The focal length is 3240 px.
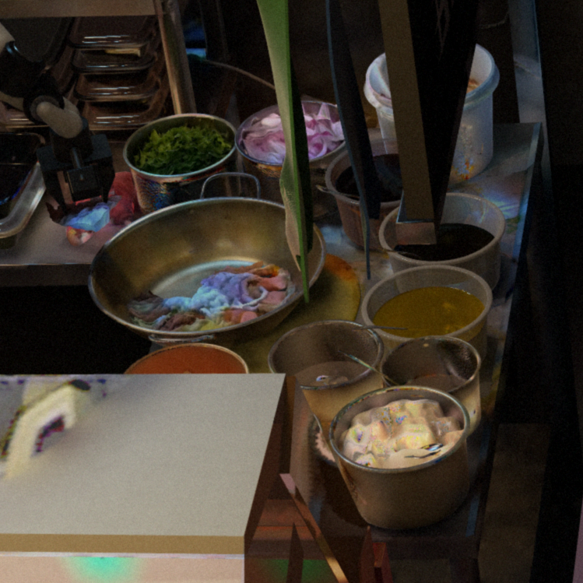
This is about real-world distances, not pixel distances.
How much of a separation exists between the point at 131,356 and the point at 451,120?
124.7 centimetres

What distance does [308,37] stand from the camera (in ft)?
17.229

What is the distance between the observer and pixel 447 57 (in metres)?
4.020

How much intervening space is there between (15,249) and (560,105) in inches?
64.42

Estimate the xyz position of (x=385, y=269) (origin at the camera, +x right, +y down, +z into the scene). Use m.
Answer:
(0.137, -0.032, 4.706)

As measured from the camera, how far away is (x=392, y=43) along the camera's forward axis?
375.9 centimetres

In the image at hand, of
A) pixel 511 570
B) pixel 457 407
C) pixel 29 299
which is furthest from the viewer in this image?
pixel 29 299

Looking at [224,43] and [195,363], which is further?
[224,43]

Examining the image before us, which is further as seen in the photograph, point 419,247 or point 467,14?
point 419,247

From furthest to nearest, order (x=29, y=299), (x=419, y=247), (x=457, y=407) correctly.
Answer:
(x=29, y=299) → (x=419, y=247) → (x=457, y=407)

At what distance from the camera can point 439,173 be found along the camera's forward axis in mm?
3938

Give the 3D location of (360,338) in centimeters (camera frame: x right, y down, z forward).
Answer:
(9.5, 6.4, 443.9)

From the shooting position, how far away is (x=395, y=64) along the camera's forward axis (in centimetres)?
377.5

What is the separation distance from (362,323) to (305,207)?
0.633 meters

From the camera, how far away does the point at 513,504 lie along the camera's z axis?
511.7 centimetres

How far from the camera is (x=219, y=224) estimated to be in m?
4.773

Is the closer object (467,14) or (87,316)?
(467,14)

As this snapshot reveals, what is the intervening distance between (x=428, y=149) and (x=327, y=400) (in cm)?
58.9

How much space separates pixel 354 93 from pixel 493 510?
140.1cm

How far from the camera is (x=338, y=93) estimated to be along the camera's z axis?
3.770 m

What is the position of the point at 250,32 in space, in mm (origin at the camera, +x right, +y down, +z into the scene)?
(-67, -421, 5262)

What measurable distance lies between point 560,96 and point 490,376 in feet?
5.924

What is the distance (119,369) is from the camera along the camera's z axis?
5161 millimetres
